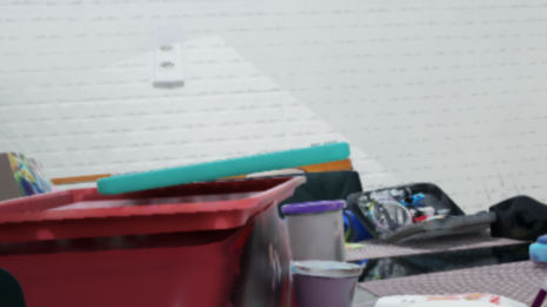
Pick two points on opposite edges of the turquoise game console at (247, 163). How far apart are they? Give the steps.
Physical span ≈ 21.7 cm
Edge pixels: (97, 186), (349, 148)
Span in pixels = √((349 - 97)² + (186 - 148)²) = 255 px
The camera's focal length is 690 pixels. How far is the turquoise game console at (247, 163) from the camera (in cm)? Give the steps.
Distance = focal length · physical span / span in pixels = 690 · 21.7 / 255 = 58.7 cm
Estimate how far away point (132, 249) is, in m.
0.417
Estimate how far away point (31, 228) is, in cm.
42.3
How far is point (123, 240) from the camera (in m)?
0.460
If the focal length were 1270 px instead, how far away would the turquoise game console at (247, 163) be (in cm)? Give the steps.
Distance = focal length · physical span / span in pixels = 1270 · 21.7 / 255 = 108.1 cm
